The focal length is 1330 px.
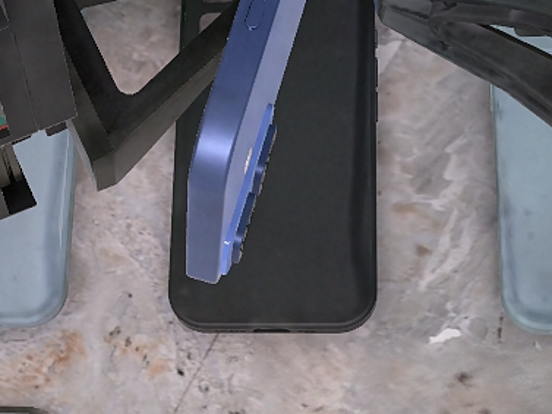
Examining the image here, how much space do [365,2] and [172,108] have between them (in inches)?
7.49

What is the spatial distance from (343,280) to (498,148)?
0.244 ft

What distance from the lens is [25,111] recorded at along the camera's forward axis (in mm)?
285

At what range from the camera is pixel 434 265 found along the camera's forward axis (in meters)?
0.481

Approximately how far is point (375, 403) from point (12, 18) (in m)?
0.251

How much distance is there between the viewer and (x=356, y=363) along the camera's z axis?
0.470 metres

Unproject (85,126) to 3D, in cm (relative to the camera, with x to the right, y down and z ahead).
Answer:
(-4.7, -2.0, 32.9)

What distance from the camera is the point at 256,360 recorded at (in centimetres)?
47.3

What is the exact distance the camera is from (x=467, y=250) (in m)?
0.482

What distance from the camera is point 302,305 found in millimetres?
468

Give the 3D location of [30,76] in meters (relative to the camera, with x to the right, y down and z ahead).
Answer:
(-0.051, -0.027, 0.274)

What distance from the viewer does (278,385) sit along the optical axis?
469mm

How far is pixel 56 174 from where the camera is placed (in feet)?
1.617

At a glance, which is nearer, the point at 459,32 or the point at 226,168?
the point at 226,168

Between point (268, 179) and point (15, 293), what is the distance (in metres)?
0.101

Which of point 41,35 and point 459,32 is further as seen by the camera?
point 459,32

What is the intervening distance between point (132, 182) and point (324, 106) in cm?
7.7

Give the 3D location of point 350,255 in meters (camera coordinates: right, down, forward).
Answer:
(0.026, 0.017, 0.473)

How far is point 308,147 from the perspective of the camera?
1.606 feet

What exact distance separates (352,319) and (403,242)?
0.039 metres
